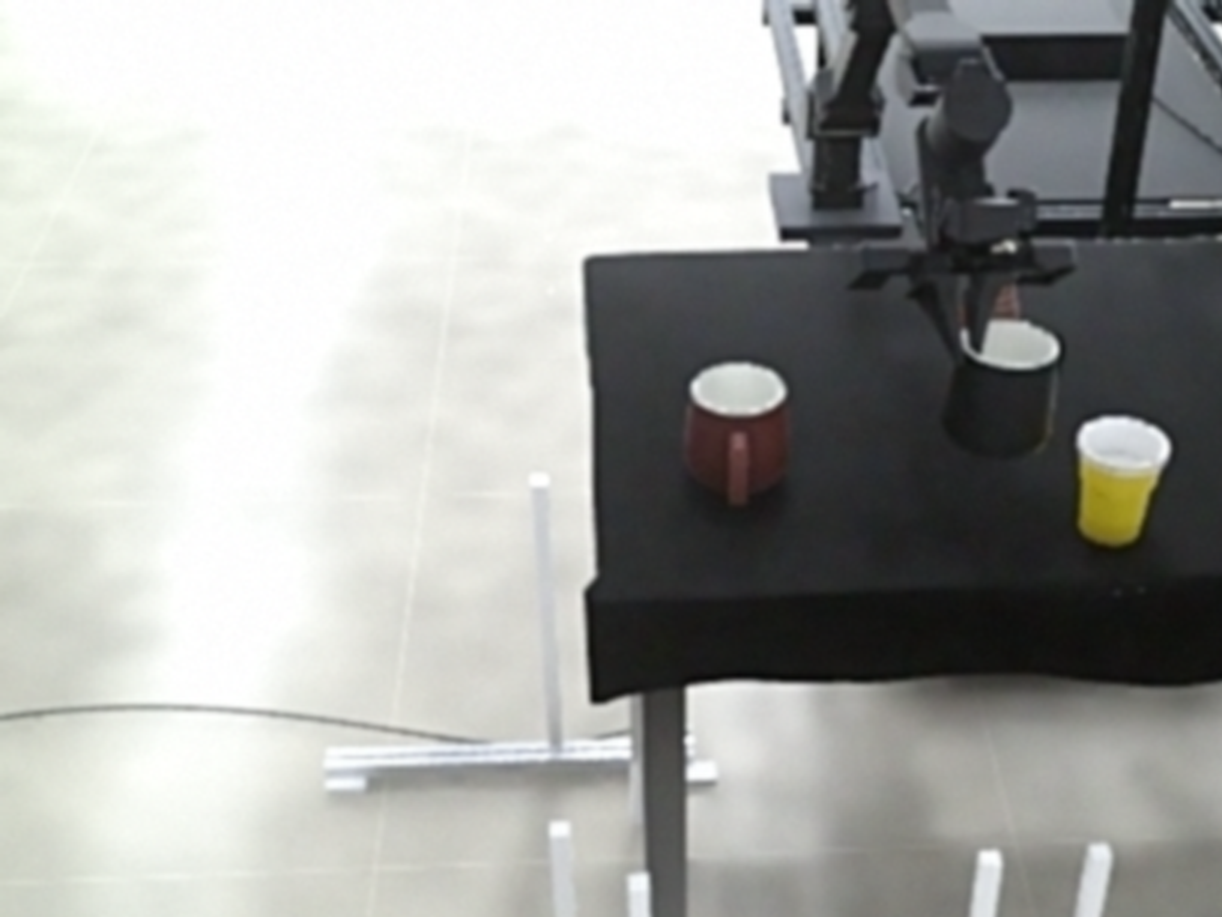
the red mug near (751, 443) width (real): 0.1 m
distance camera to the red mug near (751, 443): 1.5 m
